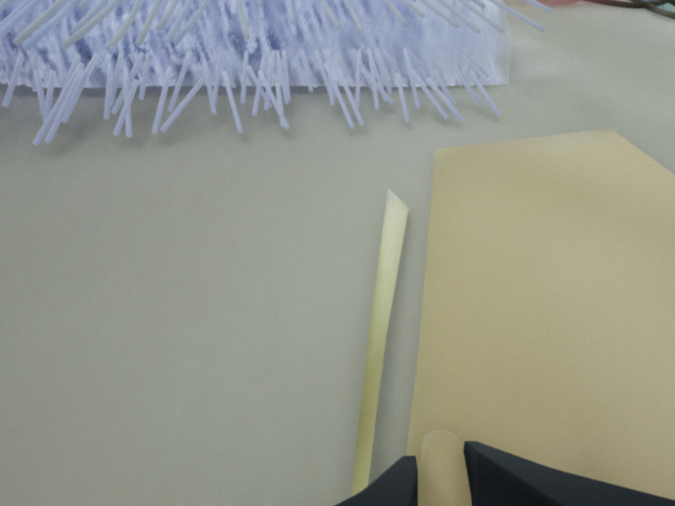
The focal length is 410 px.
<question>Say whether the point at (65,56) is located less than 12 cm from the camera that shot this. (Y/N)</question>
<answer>N</answer>
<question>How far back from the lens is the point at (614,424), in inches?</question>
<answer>3.5 in</answer>
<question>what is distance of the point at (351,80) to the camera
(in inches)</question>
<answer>10.6 in</answer>
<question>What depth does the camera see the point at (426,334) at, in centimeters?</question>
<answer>11.7 cm</answer>
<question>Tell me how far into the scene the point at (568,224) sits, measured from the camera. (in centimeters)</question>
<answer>14.5 cm</answer>
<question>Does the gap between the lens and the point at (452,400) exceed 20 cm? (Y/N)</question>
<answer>N</answer>
